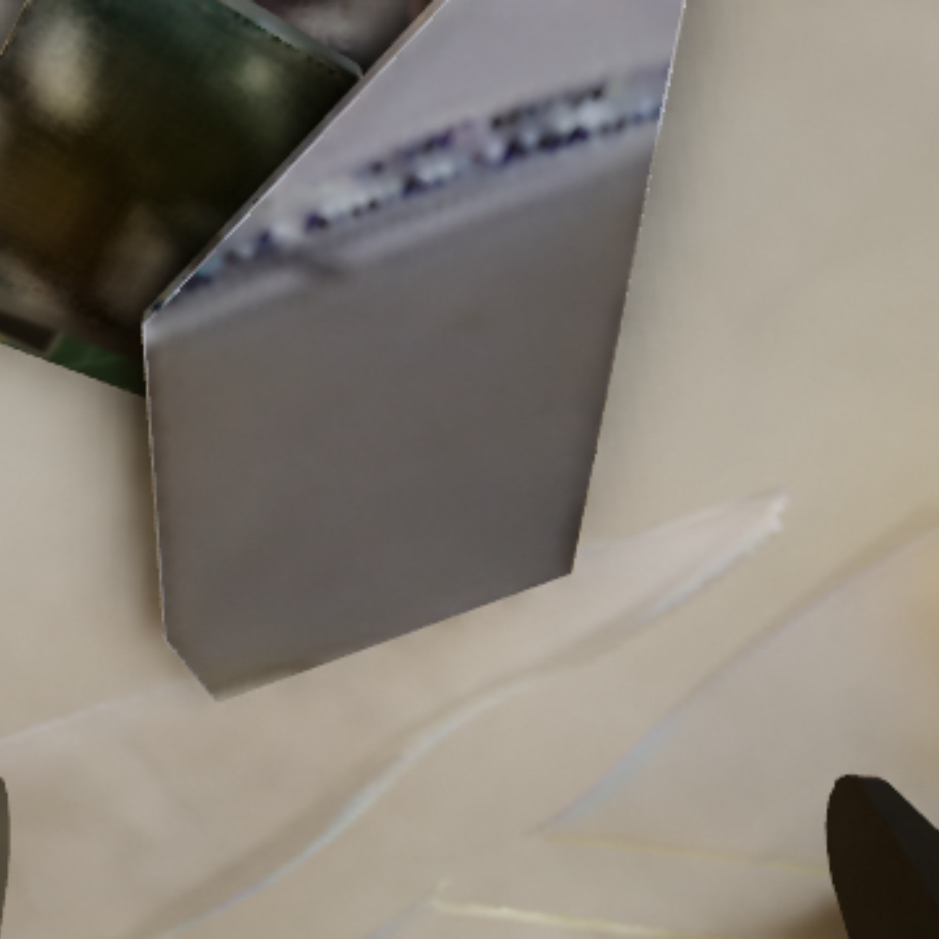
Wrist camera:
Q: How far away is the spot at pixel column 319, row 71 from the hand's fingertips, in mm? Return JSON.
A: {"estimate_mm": 49}
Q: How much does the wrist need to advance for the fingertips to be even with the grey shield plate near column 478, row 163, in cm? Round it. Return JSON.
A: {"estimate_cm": 3}
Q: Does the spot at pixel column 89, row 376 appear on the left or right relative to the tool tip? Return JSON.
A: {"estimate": "left"}
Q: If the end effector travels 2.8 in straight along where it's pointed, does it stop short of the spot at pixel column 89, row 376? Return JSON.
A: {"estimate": false}
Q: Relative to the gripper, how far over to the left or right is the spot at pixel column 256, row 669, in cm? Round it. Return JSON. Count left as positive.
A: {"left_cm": 1}
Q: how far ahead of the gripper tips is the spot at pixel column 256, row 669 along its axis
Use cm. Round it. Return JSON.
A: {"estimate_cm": 4}
